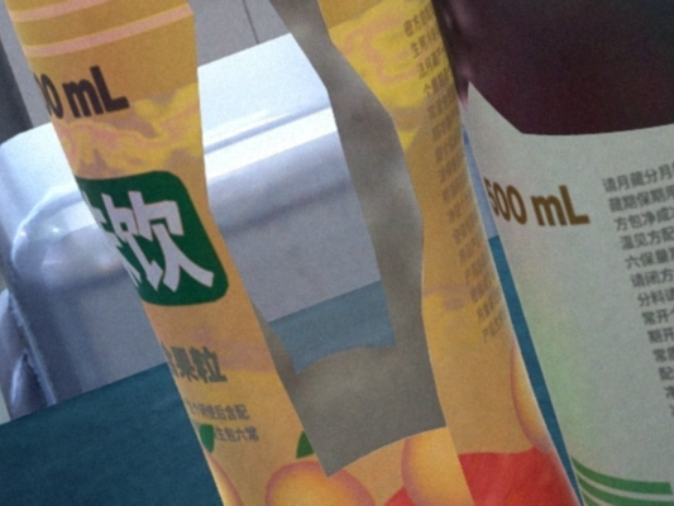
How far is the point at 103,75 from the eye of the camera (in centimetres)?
33.4

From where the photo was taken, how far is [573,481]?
499mm

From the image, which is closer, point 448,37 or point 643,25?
point 643,25

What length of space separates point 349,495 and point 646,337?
5.5 centimetres

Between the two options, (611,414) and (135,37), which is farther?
(611,414)

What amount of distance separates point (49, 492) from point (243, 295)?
27.6cm

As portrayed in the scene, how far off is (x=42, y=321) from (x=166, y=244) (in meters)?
0.48

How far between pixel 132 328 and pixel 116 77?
1.601 feet

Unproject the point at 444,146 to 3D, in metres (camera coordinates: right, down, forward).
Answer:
(0.017, -0.017, 0.351)

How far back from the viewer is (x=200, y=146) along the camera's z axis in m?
0.33

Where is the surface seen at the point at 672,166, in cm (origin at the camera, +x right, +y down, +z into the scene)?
(5.1, -1.3, 33.2)

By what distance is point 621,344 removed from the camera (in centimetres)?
34.6

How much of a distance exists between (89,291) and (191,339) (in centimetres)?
46.1

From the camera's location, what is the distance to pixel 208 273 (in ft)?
1.13

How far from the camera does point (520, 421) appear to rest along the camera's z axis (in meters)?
0.37

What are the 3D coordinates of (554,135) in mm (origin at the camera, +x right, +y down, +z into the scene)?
(34, -18, 337)

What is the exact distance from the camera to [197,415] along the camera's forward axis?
36.5 centimetres

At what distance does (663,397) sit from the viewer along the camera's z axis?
1.137 feet

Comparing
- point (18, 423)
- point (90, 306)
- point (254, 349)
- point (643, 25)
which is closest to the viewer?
point (643, 25)

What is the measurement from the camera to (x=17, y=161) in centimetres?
92.1

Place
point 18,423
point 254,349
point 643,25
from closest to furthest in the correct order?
point 643,25 < point 254,349 < point 18,423

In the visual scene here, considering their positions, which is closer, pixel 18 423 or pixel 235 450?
pixel 235 450
